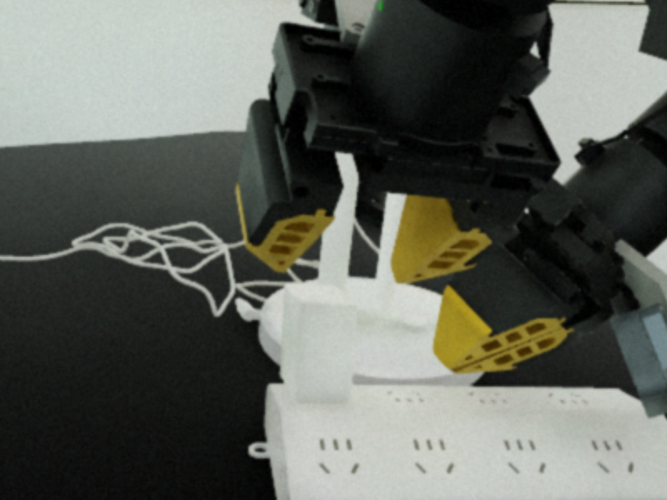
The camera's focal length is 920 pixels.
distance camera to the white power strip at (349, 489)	40.1 cm.
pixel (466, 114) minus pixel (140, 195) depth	-51.8 cm.
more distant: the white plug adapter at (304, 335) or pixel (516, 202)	The white plug adapter at (304, 335).
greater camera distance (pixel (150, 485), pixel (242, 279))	Pixel (242, 279).
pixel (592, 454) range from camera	44.1 cm.
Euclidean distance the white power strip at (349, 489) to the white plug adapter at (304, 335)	8.1 cm.
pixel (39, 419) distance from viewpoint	47.9 cm.
